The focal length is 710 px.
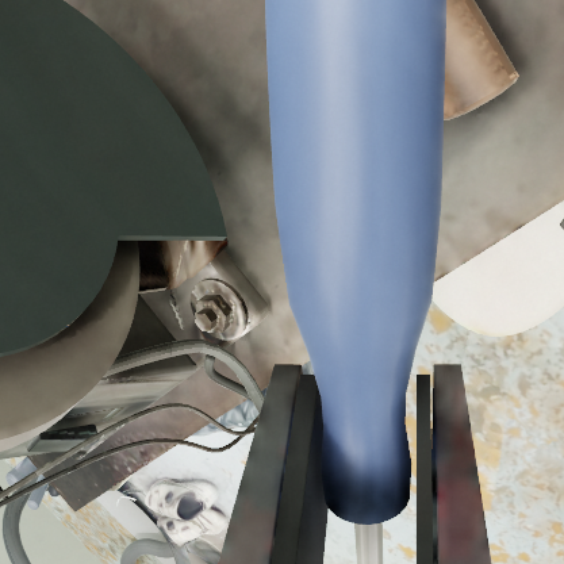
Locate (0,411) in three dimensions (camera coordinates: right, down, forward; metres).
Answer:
(-0.054, 0.024, 0.128)

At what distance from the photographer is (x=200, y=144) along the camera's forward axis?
0.227 m

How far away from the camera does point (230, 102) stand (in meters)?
0.214

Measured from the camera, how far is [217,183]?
0.755ft

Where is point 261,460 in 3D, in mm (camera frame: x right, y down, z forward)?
(-3, 24, 94)

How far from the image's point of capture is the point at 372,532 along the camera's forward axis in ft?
0.358

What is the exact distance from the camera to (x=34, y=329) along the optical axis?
0.131m

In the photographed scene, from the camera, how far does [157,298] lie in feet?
0.814

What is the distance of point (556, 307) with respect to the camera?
3.120ft

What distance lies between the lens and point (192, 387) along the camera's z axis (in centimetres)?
27.9

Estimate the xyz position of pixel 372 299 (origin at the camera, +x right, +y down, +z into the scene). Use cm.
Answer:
(1.0, 0.2, 8.1)

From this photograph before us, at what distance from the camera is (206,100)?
219 millimetres
